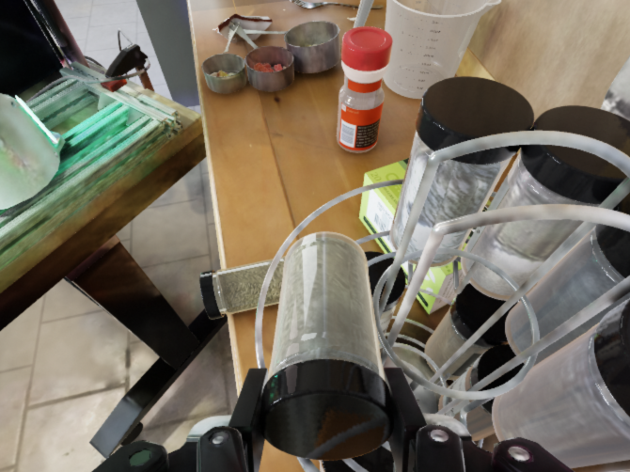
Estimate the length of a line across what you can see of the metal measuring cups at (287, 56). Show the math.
Actual size ~ 19.6 cm
Edges: (209, 56), (340, 56)
Size in the image = 340 - 209 = 131 px
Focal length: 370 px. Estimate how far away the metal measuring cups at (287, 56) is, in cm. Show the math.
Distance from the camera = focal length * actual size / size in the image = 370 * 19.6 / 131 = 55.4 cm
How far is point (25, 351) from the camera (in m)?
1.252
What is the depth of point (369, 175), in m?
0.362
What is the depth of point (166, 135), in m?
0.637
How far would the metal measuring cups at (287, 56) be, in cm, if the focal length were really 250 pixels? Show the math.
Distance from the camera = focal length * actual size / size in the image = 250 * 19.6 / 131 = 37.4 cm
